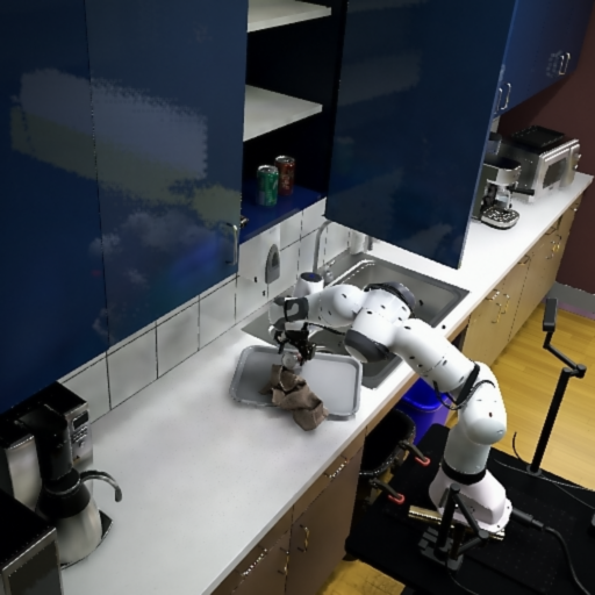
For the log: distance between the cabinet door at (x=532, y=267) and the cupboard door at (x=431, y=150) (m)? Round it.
2.3 meters
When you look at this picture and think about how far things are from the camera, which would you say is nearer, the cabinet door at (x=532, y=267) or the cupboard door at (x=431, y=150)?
the cupboard door
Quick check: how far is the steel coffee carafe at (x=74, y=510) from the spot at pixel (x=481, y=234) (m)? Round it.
2.4 meters
